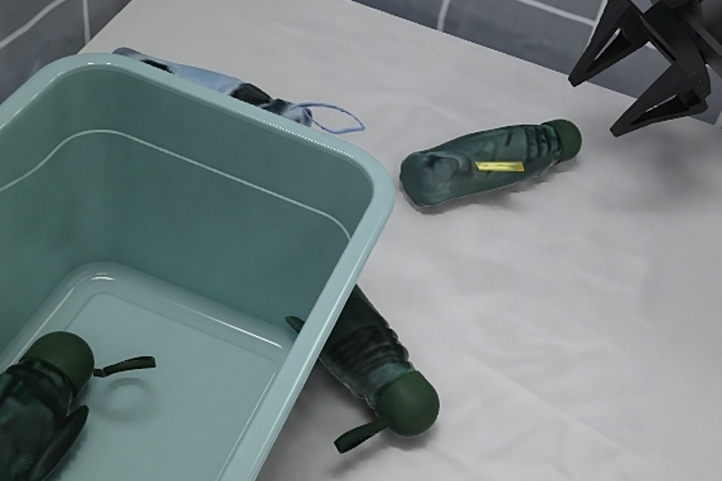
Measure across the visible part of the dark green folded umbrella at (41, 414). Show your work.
Physical size: about 5.9 cm
Endpoints: (0, 374), (73, 445)
Size in pixels = sqrt((73 - 0)^2 + (445 - 374)^2) = 102 px
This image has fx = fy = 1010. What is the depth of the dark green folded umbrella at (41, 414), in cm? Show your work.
Depth = focal length * physical size / size in pixels = 1010 * 5.9 / 102 = 58.4 cm
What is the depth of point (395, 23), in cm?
101.7
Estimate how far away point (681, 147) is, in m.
0.98
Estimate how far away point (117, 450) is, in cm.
61.3
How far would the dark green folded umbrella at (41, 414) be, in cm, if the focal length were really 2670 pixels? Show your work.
Depth = focal length * physical size / size in pixels = 2670 * 5.9 / 102 = 154.4 cm
